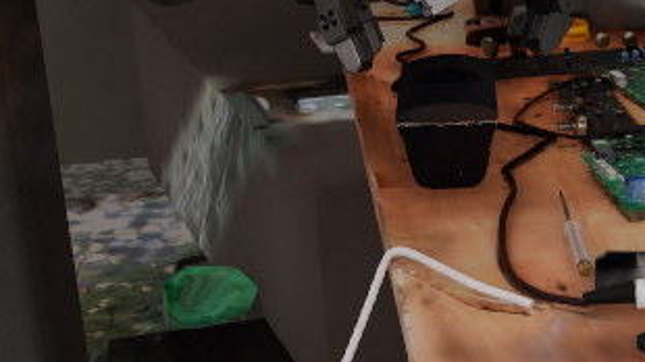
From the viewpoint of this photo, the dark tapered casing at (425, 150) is 37.1 inches away.
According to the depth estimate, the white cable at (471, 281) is 30.8 inches from the camera.
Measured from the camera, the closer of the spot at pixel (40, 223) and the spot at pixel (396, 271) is the spot at pixel (396, 271).
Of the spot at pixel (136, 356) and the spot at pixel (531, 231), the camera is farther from the spot at pixel (136, 356).
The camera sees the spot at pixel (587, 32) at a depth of 52.6 inches.
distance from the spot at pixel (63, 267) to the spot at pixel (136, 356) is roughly 48.2 inches
